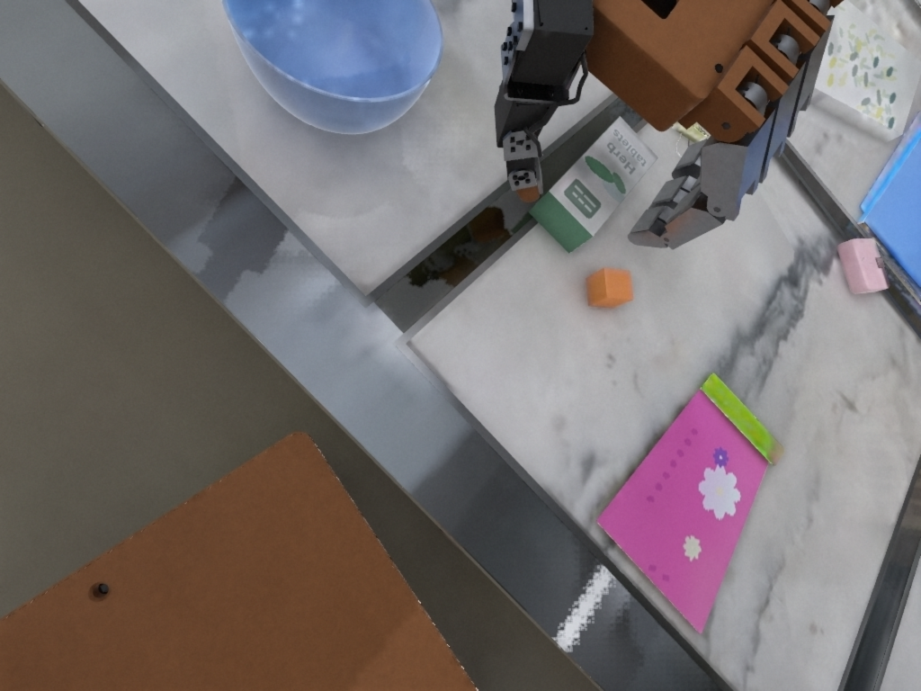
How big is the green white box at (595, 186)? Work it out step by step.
True size ≈ 13.4 cm
Edge pixels: (550, 234), (641, 139)
Size in pixels = √((641 − 550)² + (234 − 139)²) = 132 px
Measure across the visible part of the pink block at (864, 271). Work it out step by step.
True size ≈ 6.9 cm
Edge pixels: (855, 239), (871, 292)
Size in pixels = √((871 − 855)² + (292 − 239)²) = 55 px
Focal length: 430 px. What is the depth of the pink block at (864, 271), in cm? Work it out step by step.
Depth = focal length × true size ÷ size in pixels = 430 × 6.9 ÷ 55 = 53.9 cm
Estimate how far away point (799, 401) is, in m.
0.474
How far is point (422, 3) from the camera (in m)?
0.329
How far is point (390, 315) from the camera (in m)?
0.344
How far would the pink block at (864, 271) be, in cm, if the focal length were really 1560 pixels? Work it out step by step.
Depth = focal length × true size ÷ size in pixels = 1560 × 6.9 ÷ 55 = 195.7 cm
